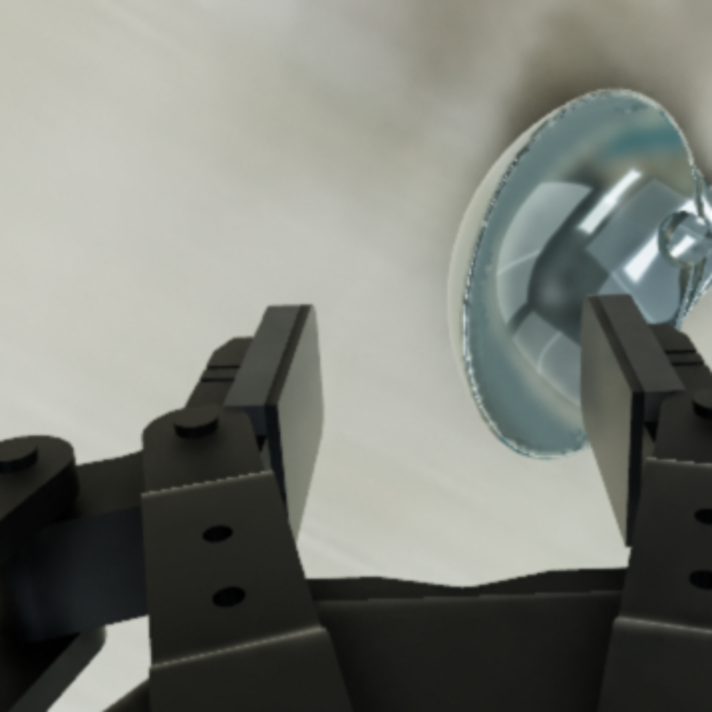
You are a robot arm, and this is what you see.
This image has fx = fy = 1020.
viewer distance to the point at (34, 229):
229 millimeters.
Euclidean the point at (456, 639)–the point at (8, 492):
50 millimeters.
which farther the point at (705, 663) or the ladle at (575, 176):
The ladle at (575, 176).
camera depth of the point at (386, 239):
224 millimeters.
true distance the ladle at (575, 176) to the point at (34, 229):
117 millimeters.
the point at (335, 442) vs the point at (456, 639) farther:
The point at (335, 442).
depth to the point at (8, 492):
108 millimeters.
